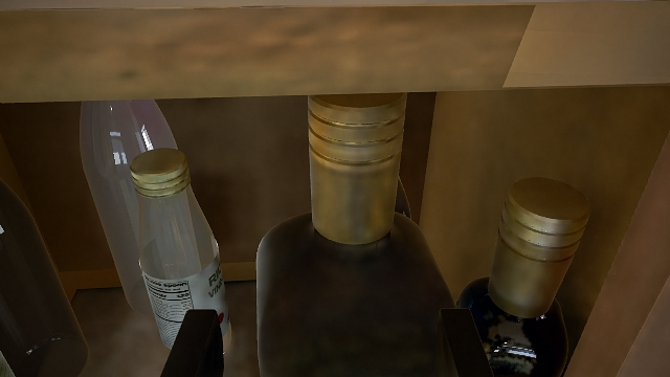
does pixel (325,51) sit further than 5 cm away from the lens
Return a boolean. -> true
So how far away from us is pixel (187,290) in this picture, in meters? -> about 0.333 m
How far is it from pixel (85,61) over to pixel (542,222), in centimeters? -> about 14.4 cm
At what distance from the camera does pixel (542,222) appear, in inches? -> about 6.6 in
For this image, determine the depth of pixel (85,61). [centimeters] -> about 10.1 cm
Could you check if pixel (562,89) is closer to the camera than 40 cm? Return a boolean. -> true
